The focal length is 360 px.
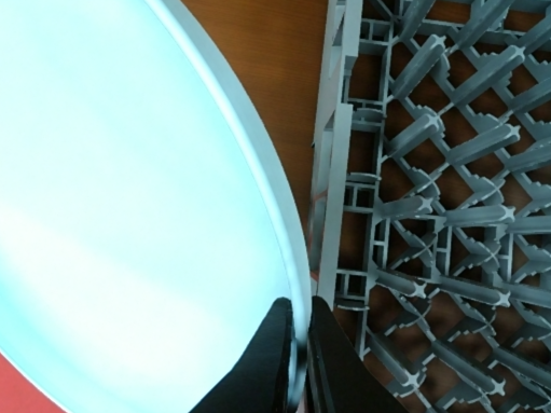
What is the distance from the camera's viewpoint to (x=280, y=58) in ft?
1.06

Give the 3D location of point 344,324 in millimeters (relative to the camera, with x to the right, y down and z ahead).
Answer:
(59, 100, 303)

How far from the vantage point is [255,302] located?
4.19 inches

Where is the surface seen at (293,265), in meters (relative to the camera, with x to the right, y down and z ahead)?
(0.003, 0.011, 0.066)

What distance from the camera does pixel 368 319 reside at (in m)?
0.30

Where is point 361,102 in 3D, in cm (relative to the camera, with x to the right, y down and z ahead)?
(7.3, -8.7, 30.2)

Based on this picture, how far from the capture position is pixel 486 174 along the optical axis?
312 mm

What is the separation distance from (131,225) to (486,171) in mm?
305

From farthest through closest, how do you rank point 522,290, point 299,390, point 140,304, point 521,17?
point 521,17 > point 522,290 > point 140,304 > point 299,390

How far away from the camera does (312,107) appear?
319mm

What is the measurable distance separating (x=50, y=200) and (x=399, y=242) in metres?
0.26

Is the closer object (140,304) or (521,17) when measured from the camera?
(140,304)

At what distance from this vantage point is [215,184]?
3.75 inches

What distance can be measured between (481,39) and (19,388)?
0.49 metres

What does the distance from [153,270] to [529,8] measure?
1.283 feet

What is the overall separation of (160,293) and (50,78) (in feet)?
0.24

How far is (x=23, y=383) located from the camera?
300mm

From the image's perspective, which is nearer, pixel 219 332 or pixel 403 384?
pixel 219 332

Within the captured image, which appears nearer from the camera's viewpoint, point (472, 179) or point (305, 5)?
point (472, 179)

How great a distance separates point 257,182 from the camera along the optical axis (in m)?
0.06

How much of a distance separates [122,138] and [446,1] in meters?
0.34

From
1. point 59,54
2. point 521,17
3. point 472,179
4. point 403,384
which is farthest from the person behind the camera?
point 521,17

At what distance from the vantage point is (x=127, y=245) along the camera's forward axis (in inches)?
4.97
